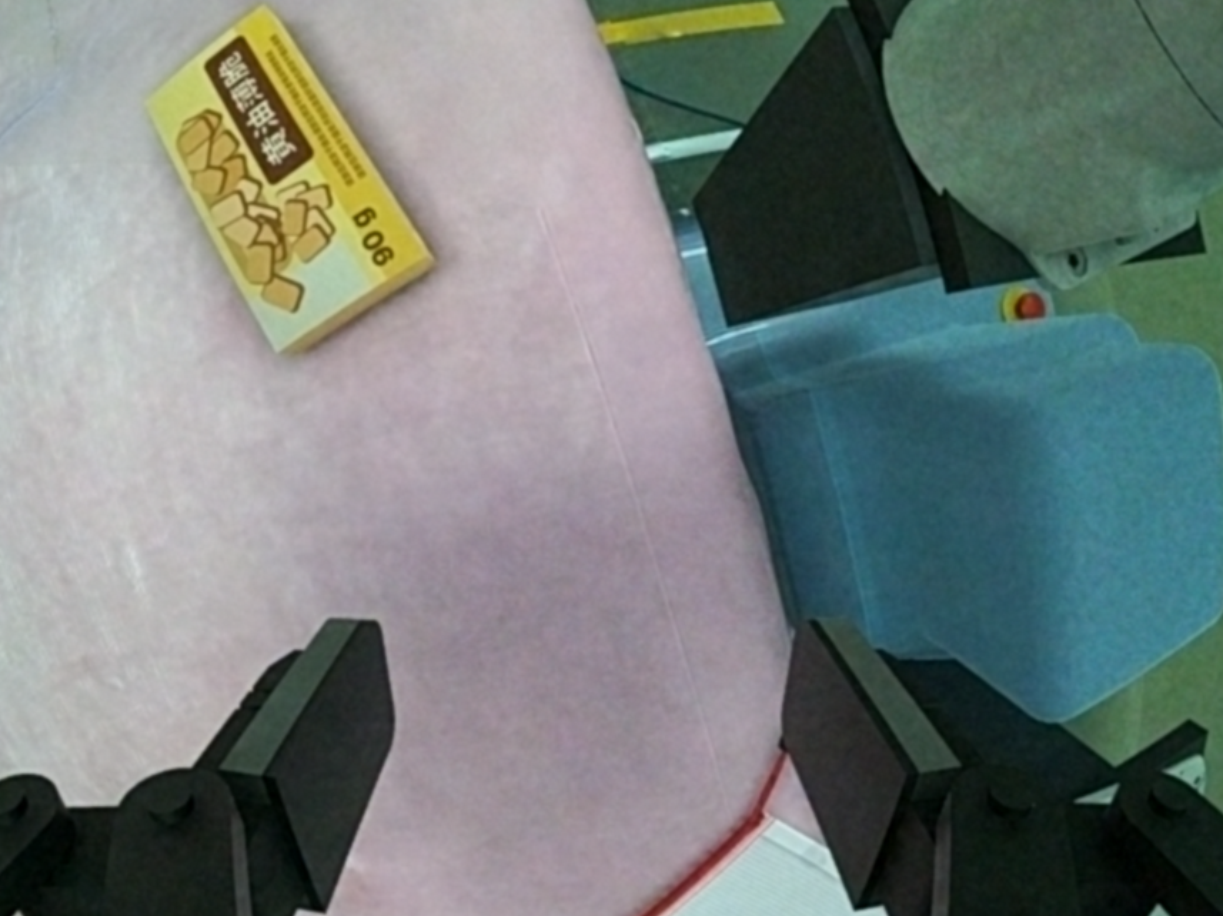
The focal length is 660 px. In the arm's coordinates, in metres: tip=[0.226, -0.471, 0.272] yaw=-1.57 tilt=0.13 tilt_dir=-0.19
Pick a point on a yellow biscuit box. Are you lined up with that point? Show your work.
Yellow biscuit box: at (284, 233)
Spot straight below the gripper: (573, 485)
Error right in the image ≈ -0.119 m
Error up in the image ≈ 0.109 m
Image right, in the arm's axes = (cos(yaw), sin(yaw)) = (cos(-1.57), sin(-1.57)) = (0.001, -1.000)
Image up, in the arm's axes = (-sin(yaw), cos(yaw)) = (1.000, 0.001)
Move = error right * image right + error up * image up = -0.119 * (0.001, -1.000) + 0.109 * (1.000, 0.001) = (0.109, 0.119) m
Target = tip + move = (0.226, -0.471) + (0.109, 0.119) = (0.335, -0.352) m
Distance to move = sqrt(0.109^2 + 0.119^2) = 0.161 m
Lined up (within 0.02 m)? 0.161 >= 0.02, so no
